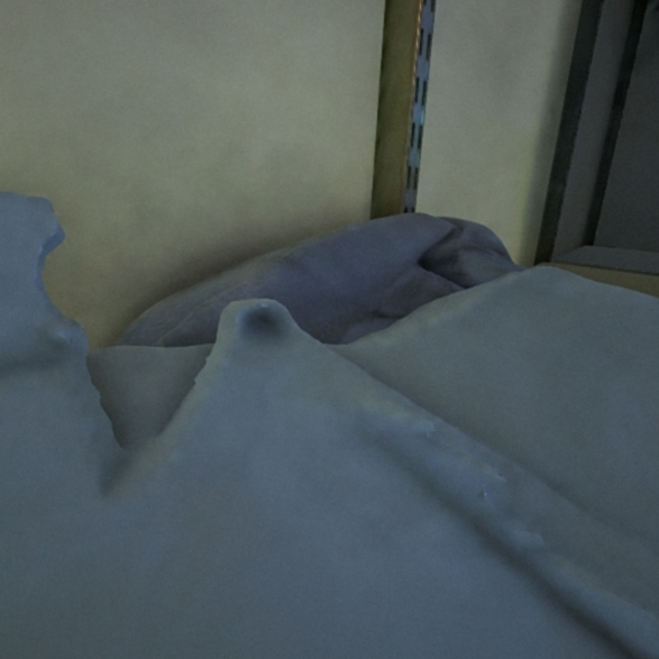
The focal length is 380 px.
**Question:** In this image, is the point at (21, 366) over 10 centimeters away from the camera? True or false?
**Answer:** False.

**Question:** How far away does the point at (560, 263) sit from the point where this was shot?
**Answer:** 74.3 centimeters.

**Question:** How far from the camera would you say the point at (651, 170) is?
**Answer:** 105.6 centimeters.

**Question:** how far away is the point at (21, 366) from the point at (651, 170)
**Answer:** 151.1 centimeters.

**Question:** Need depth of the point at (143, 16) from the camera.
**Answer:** 16.4 centimeters.

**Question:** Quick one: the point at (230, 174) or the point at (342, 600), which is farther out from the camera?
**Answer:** The point at (230, 174).

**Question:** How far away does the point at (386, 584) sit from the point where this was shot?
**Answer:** 5.3 centimeters.

